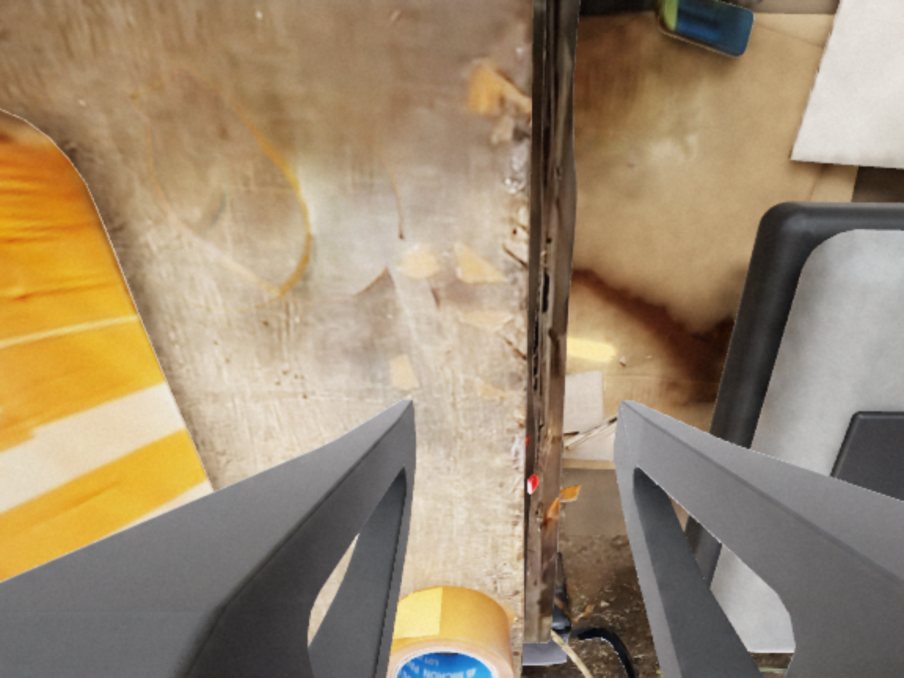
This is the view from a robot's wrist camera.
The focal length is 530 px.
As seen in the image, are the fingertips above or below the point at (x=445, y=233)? below
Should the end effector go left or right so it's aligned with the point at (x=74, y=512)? left
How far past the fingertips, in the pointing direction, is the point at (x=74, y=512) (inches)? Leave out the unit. 5.1
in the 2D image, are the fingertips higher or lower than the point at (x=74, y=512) higher
